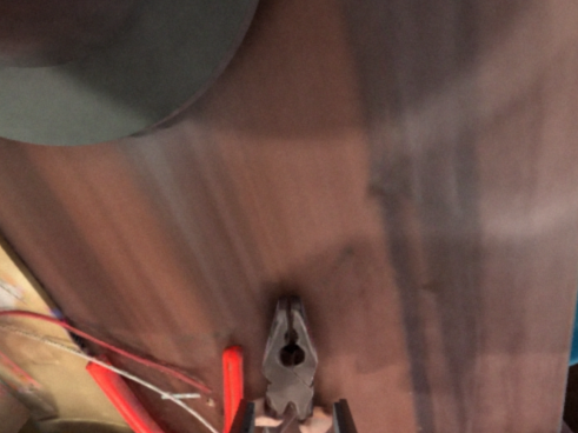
farther of the surface at (284, 358) and the surface at (143, 6) - the surface at (284, 358)
farther of the surface at (54, 426) and the surface at (7, 264) - the surface at (54, 426)
farther of the surface at (107, 372) and the surface at (154, 5) - the surface at (107, 372)
farther of the pink handled pliers at pixel (298, 382) and the surface at (233, 426) - the pink handled pliers at pixel (298, 382)
range the surface at (154, 5) to the surface at (143, 6) - 0.3 centimetres
